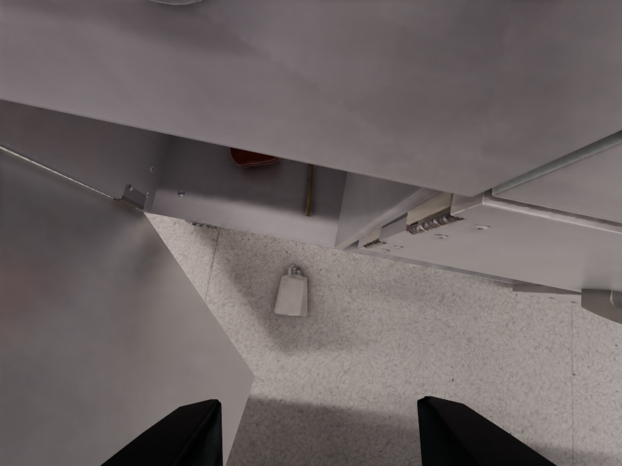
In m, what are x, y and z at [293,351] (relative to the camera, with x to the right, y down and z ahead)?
(-0.027, 0.188, 0.457)

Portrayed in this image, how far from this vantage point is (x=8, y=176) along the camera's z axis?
0.569 ft

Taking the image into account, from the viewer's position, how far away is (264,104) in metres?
0.064

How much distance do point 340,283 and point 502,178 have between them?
0.414 m

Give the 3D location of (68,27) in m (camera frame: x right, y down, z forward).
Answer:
(-0.044, -0.037, 0.052)

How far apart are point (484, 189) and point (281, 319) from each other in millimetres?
418

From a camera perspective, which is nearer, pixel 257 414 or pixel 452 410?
pixel 452 410

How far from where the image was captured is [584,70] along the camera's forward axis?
0.136 ft

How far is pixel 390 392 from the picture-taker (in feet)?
1.505

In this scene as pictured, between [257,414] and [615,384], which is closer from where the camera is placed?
[257,414]

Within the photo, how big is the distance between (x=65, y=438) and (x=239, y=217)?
27.6 cm

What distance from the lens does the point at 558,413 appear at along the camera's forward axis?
0.474m

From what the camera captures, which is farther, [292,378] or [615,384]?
[615,384]

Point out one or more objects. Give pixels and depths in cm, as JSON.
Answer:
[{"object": "white container", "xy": [288, 294], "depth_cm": 42.7}]

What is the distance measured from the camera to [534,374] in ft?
1.577

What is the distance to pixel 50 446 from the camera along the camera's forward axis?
0.100 meters

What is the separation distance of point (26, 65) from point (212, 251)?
422 millimetres

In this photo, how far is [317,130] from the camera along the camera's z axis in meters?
0.071
